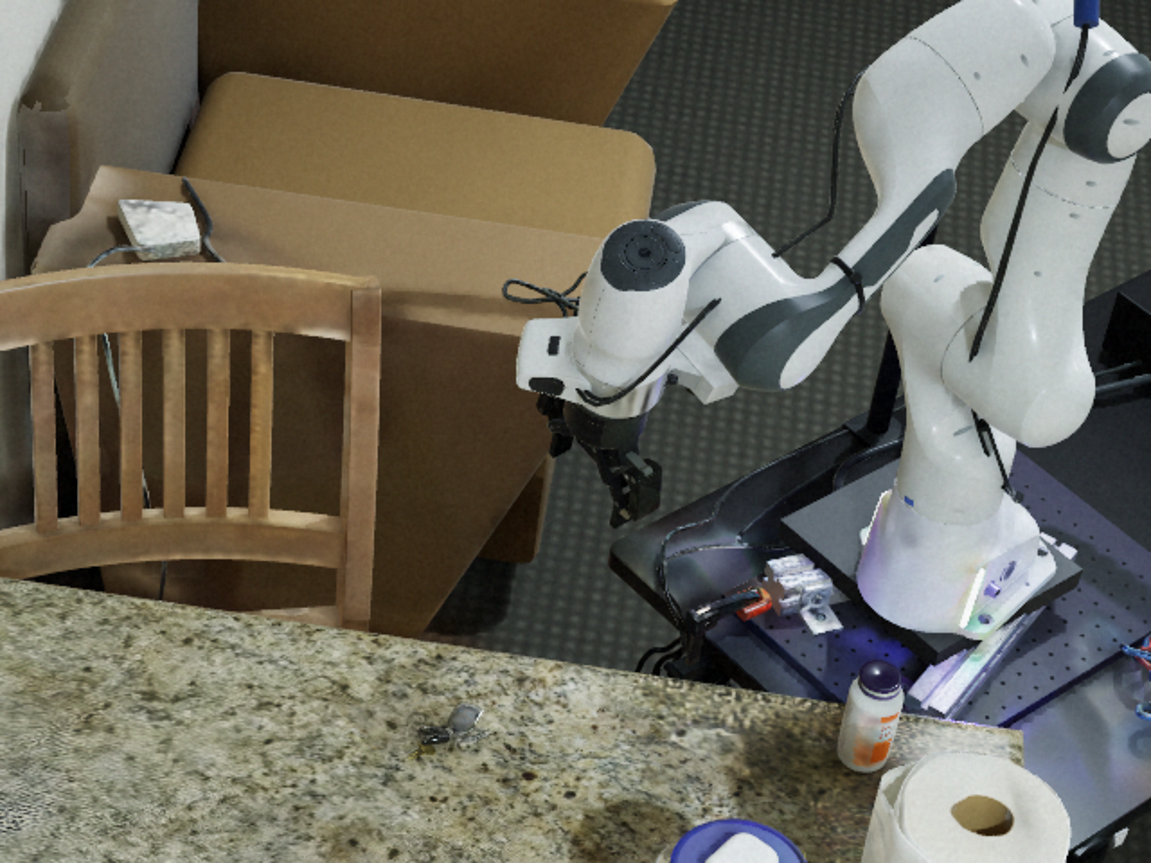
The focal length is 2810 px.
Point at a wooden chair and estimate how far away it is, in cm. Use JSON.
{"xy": [51, 308], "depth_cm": 284.9}
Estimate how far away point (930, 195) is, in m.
2.375
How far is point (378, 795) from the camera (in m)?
2.468
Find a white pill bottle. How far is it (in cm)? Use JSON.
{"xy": [874, 725], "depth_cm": 250.5}
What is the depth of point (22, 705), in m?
2.504
